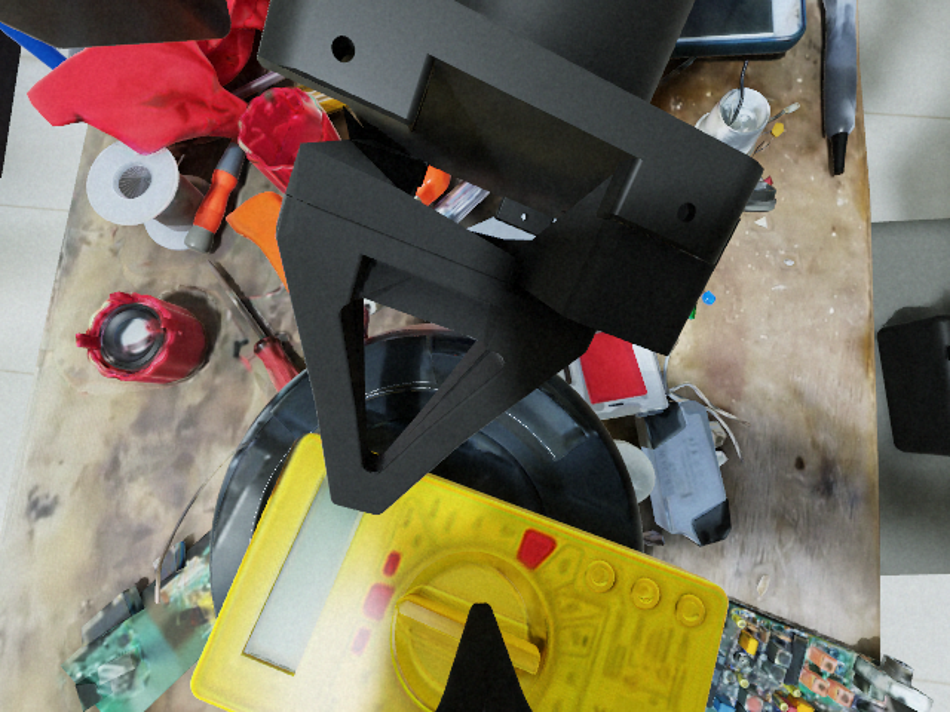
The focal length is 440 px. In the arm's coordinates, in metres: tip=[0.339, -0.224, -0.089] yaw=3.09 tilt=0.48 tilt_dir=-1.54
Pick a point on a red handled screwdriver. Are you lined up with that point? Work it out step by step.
Red handled screwdriver: at (287, 371)
Where the gripper would land: (481, 603)
Error right in the image ~ -0.118 m
Error up in the image ~ 0.079 m
Image right, in the arm's axes = (cos(yaw), sin(yaw)) = (cos(3.09), sin(3.09)) = (-0.999, 0.052)
Image up, in the arm's axes = (-sin(yaw), cos(yaw)) = (-0.052, -0.999)
Move = error right * image right + error up * image up = -0.118 * (-0.999, 0.052) + 0.079 * (-0.052, -0.999) = (0.114, -0.085) m
Target = tip + move = (0.339, -0.224) + (0.114, -0.085) = (0.453, -0.309) m
Distance to move = sqrt(0.114**2 + (-0.085)**2) = 0.142 m
Lined up (within 0.02 m)? 0.142 >= 0.02, so no
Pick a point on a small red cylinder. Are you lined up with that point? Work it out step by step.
Small red cylinder: at (156, 325)
Where the gripper would land: (481, 603)
Error right in the image ~ -0.184 m
Error up in the image ~ 0.103 m
Image right, in the arm's axes = (cos(yaw), sin(yaw)) = (cos(3.09), sin(3.09)) = (-0.999, 0.052)
Image up, in the arm's axes = (-sin(yaw), cos(yaw)) = (-0.052, -0.999)
Move = error right * image right + error up * image up = -0.184 * (-0.999, 0.052) + 0.103 * (-0.052, -0.999) = (0.178, -0.112) m
Target = tip + move = (0.339, -0.224) + (0.178, -0.112) = (0.517, -0.336) m
Distance to move = sqrt(0.178**2 + (-0.112)**2) = 0.210 m
Lined up (within 0.02 m)? 0.210 >= 0.02, so no
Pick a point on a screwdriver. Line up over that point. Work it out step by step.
Screwdriver: at (196, 236)
Where the gripper would land: (481, 603)
Error right in the image ~ -0.180 m
Error up in the image ~ 0.164 m
Image right, in the arm's axes = (cos(yaw), sin(yaw)) = (cos(3.09), sin(3.09)) = (-0.999, 0.052)
Image up, in the arm's axes = (-sin(yaw), cos(yaw)) = (-0.052, -0.999)
Move = error right * image right + error up * image up = -0.180 * (-0.999, 0.052) + 0.164 * (-0.052, -0.999) = (0.171, -0.173) m
Target = tip + move = (0.339, -0.224) + (0.171, -0.173) = (0.510, -0.397) m
Distance to move = sqrt(0.171**2 + (-0.173)**2) = 0.243 m
Already lined up (within 0.02 m)? 0.243 >= 0.02, so no
